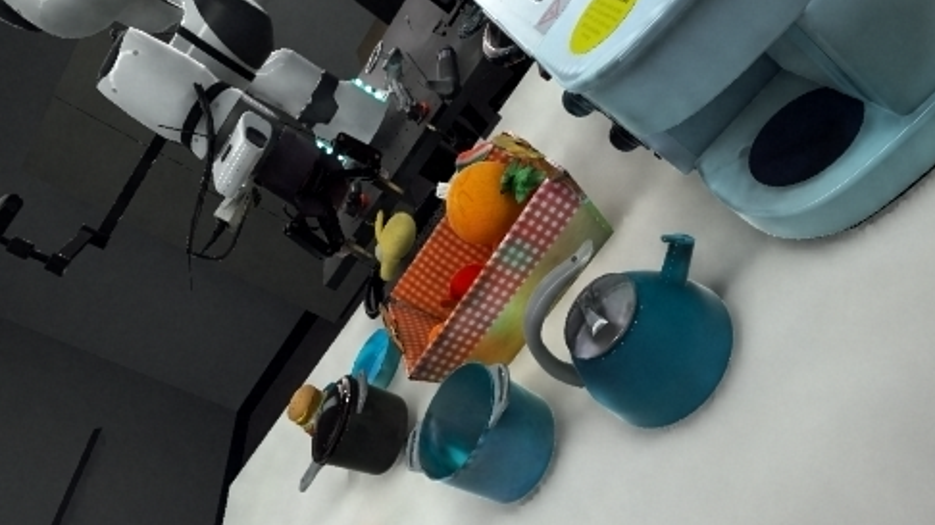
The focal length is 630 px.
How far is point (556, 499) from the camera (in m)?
0.526
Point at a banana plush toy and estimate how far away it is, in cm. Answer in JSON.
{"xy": [387, 254], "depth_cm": 104.1}
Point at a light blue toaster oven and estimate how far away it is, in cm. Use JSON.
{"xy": [780, 49], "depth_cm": 43.3}
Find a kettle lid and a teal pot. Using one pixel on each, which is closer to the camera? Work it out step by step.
Kettle lid: at (589, 320), depth ~ 45.7 cm
Teal pot: at (489, 422), depth ~ 51.8 cm
Depths: 45.7 < 51.8
Closer: kettle lid
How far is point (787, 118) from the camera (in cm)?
45.2
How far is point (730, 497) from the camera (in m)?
0.399
